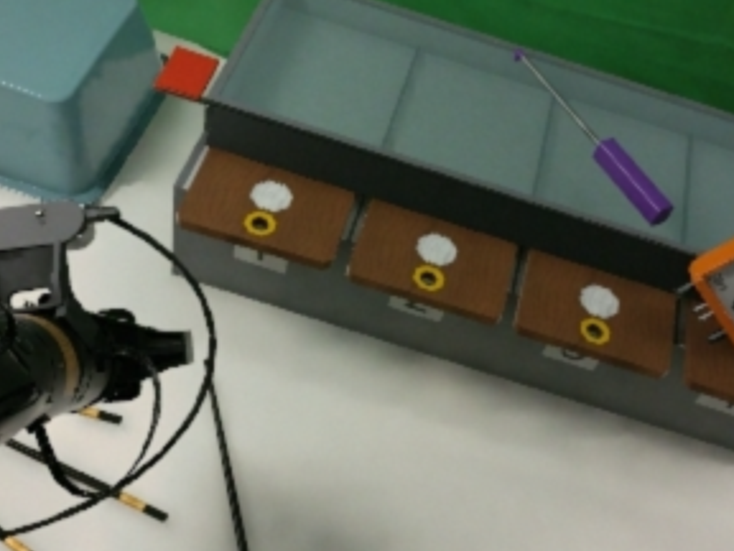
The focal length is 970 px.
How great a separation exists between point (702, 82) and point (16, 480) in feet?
2.279

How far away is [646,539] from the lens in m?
0.754

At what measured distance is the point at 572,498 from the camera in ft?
2.514

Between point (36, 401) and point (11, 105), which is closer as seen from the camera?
point (36, 401)

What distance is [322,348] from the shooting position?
0.816m

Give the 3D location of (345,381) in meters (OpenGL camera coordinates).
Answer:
(-0.018, -0.088, -0.799)

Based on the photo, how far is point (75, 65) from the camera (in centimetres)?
84.3

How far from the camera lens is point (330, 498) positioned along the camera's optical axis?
0.730m

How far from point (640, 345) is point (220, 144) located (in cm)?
35.7

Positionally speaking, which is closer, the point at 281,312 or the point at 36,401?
the point at 36,401

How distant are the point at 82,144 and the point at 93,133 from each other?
0.018 meters

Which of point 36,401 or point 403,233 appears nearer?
point 36,401

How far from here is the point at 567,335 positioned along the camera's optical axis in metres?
0.714

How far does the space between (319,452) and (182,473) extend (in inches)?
4.17

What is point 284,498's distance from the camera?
2.376 feet

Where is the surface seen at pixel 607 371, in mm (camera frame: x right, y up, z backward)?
(197, -78, -785)

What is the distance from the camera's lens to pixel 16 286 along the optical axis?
20.69 inches
